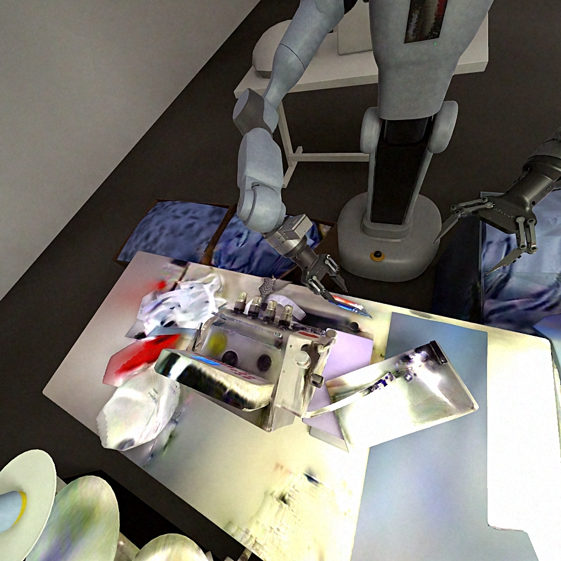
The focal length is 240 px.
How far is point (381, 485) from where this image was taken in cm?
45.4

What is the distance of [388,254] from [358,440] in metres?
1.017

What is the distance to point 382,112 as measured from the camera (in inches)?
27.84

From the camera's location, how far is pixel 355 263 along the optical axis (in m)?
1.326

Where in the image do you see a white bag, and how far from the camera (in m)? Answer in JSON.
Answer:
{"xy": [154, 405], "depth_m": 0.579}

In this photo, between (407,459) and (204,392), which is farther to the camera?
(407,459)

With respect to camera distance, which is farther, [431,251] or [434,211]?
[434,211]

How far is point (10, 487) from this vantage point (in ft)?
1.180

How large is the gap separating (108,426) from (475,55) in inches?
74.01

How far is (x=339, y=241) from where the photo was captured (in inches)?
54.01

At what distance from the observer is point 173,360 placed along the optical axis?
1.158 ft

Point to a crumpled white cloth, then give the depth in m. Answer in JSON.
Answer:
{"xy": [189, 306], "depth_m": 0.759}

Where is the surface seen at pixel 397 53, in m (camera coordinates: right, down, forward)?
(0.281, -0.545, 0.566)

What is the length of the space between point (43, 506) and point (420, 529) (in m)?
0.602

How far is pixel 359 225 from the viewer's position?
1.364m

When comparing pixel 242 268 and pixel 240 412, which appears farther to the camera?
pixel 242 268

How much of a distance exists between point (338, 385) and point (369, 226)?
1001 millimetres

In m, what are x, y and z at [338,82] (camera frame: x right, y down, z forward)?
(0.300, -1.029, 1.227)

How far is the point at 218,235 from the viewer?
3.908 feet
